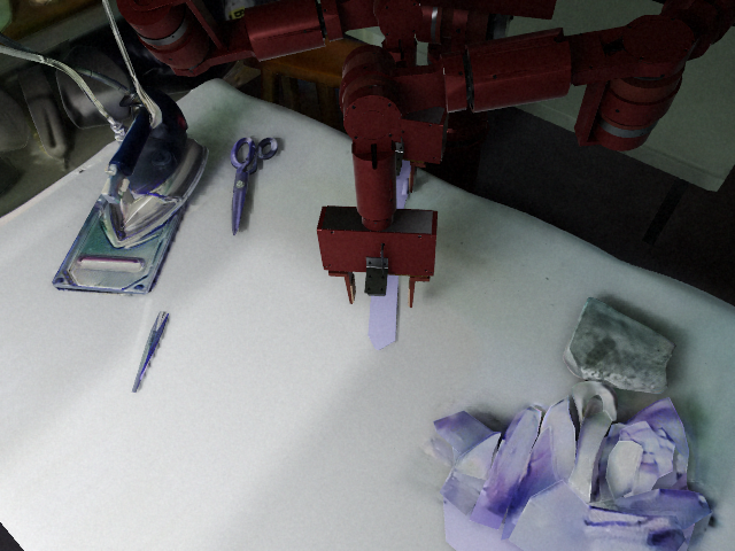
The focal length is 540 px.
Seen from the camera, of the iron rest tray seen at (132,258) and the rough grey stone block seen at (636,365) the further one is the iron rest tray.
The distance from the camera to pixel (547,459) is 0.615 m.
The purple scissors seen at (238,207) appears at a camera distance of 0.893 m.
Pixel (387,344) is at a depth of 0.737 m.
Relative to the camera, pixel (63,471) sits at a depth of 0.653 m.
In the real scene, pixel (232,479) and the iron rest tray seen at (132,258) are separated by 0.396 m, point to point.
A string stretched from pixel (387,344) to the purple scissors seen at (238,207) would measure 0.353 m.
